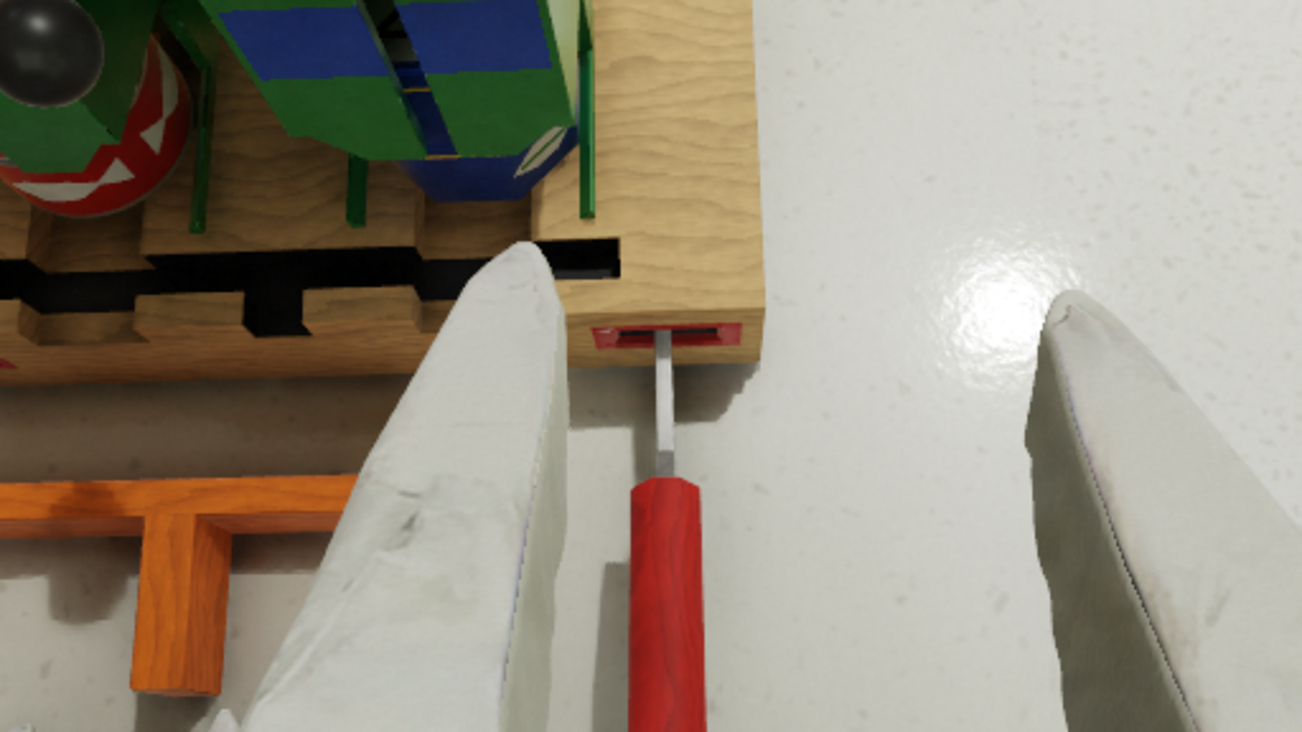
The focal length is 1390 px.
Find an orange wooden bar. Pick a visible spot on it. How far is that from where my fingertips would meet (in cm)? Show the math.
Where the fingertips would meet: at (794, 315), depth ~ 12.8 cm
Orange wooden bar: at (199, 588), depth ~ 37.0 cm
Forward = object depth - fingertip depth = 37.0 - 12.8 = 24.2 cm
Right of the fingertips ~ -13.3 cm
Down from the fingertips ~ 6.4 cm
Distance = sqrt(forward**2 + right**2 + down**2) = sqrt(24.2**2 + (-13.3)**2 + 6.4**2) = 28.3 cm
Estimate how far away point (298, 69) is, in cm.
28.7
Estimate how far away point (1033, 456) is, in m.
0.118
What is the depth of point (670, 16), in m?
0.382
